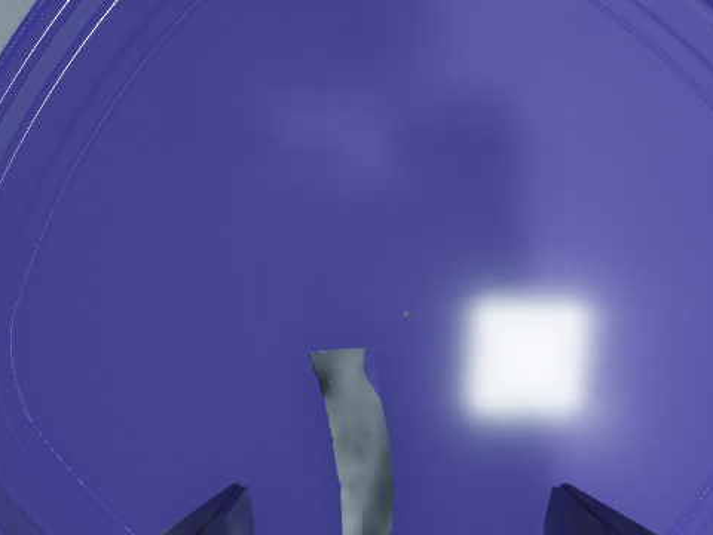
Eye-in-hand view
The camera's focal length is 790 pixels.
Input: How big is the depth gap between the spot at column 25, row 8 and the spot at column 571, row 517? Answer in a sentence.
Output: In this image, the spot at column 25, row 8 is behind the spot at column 571, row 517 by roughly 1.4 inches.
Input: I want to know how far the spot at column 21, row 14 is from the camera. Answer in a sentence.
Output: From the viewpoint of this photo, the spot at column 21, row 14 is 5.7 inches away.
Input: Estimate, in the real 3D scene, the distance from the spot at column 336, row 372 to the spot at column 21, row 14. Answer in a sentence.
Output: The distance from the spot at column 336, row 372 to the spot at column 21, row 14 is 3.4 inches.
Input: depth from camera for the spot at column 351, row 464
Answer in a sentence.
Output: Relative to the camera, the spot at column 351, row 464 sits at a depth of 5.6 inches.
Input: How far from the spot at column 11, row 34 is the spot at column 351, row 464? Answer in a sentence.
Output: The spot at column 11, row 34 lies at a distance from the spot at column 351, row 464 of about 3.9 inches.
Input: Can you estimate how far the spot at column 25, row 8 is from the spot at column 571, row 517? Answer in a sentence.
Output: The distance from the spot at column 571, row 517 to the spot at column 25, row 8 is 5.0 inches.
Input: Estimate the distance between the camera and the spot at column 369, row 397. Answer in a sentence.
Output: The spot at column 369, row 397 has a depth from the camera of 5.6 inches.
